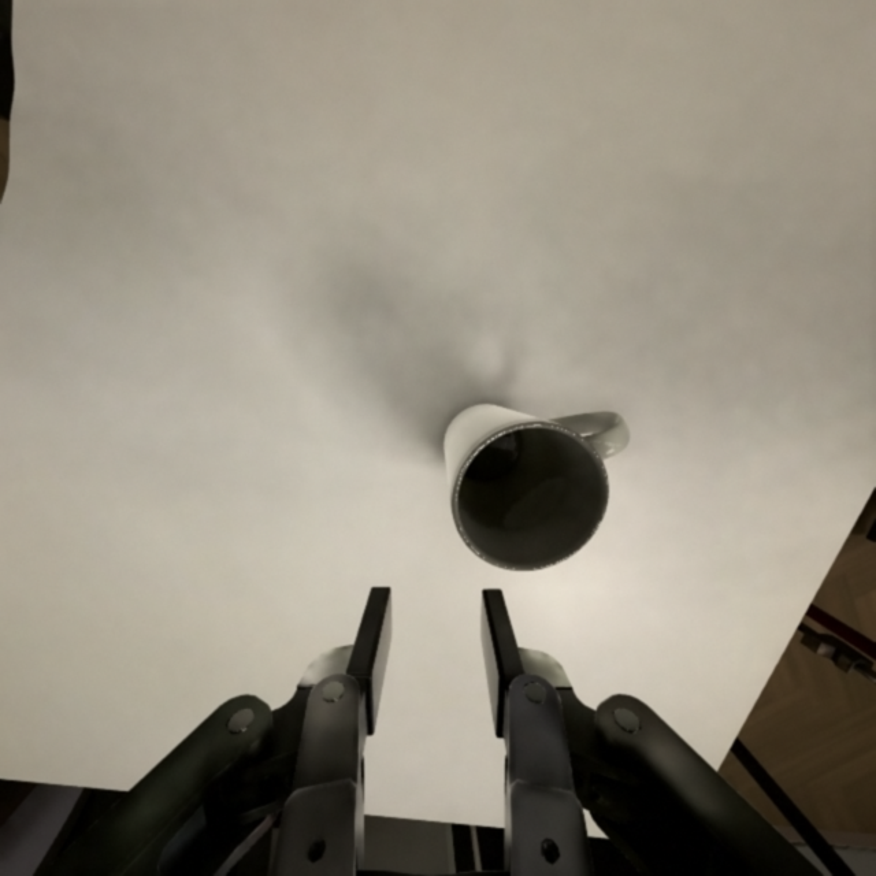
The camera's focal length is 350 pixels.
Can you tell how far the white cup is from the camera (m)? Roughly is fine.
about 0.24 m
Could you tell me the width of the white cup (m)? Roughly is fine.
about 0.09 m
